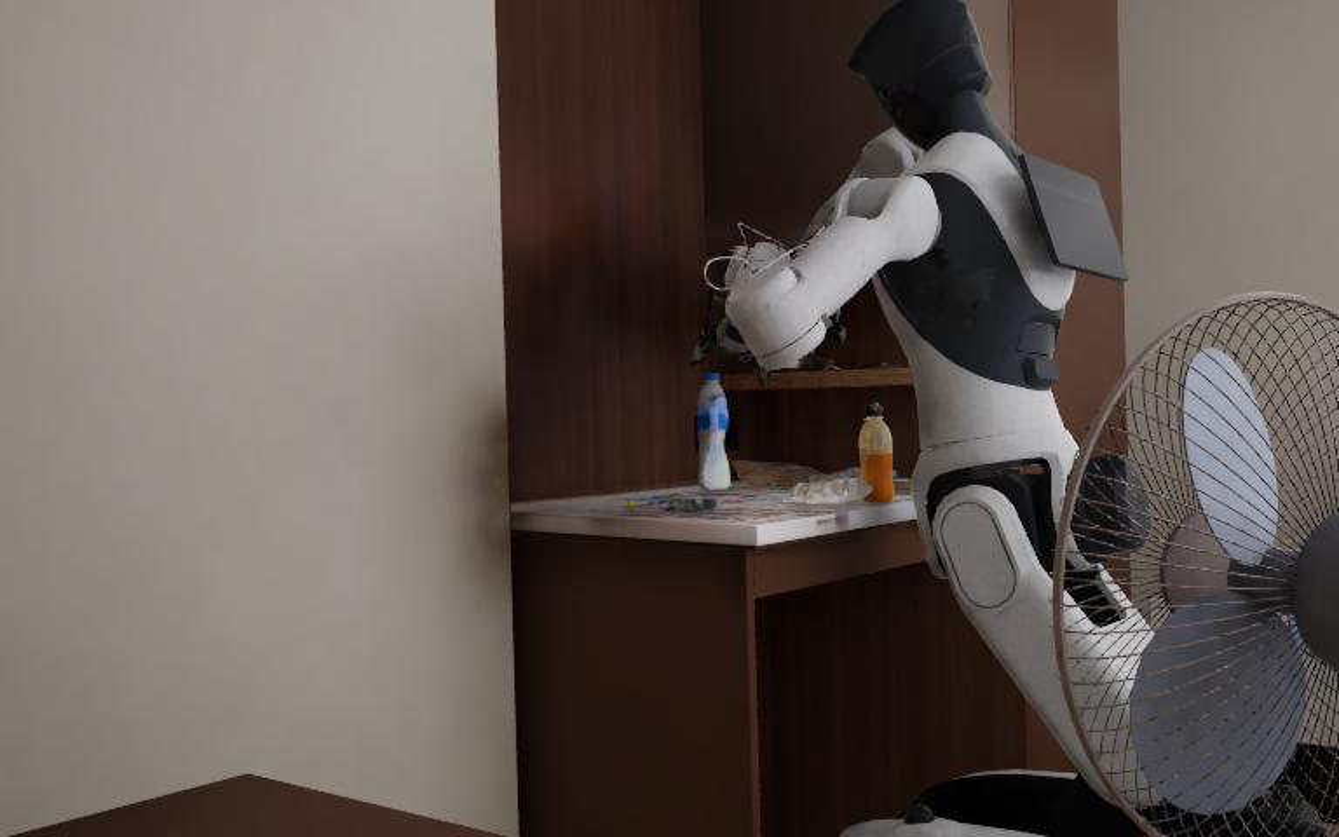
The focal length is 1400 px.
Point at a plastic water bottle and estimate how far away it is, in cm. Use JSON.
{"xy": [710, 422], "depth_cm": 277.3}
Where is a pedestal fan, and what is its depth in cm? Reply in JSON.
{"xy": [1223, 623], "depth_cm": 94.7}
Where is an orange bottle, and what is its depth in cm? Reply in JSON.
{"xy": [881, 476], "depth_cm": 238.4}
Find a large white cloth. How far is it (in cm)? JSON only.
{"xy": [804, 496], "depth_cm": 240.0}
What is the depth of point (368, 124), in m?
2.130
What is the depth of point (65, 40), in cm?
175.4
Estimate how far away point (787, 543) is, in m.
2.108
